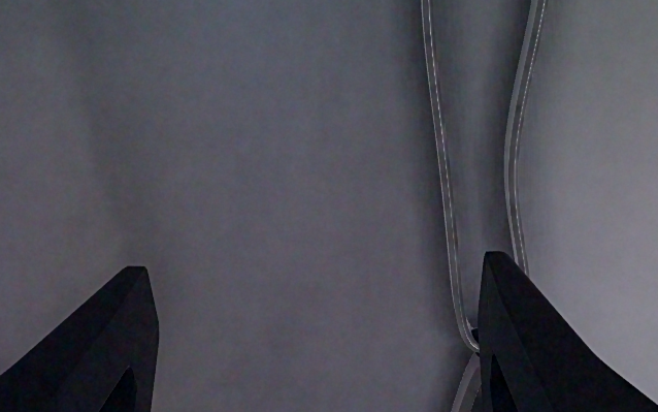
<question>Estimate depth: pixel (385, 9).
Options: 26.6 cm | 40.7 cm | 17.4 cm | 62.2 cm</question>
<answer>17.4 cm</answer>
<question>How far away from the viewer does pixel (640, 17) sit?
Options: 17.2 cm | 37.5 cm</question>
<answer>17.2 cm</answer>
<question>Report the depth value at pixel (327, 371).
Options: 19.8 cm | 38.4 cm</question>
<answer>19.8 cm</answer>
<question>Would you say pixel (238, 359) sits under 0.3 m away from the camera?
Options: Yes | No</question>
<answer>Yes</answer>
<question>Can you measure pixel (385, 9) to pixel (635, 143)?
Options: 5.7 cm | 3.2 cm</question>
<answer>5.7 cm</answer>
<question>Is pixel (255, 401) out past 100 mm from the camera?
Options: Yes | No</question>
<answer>Yes</answer>
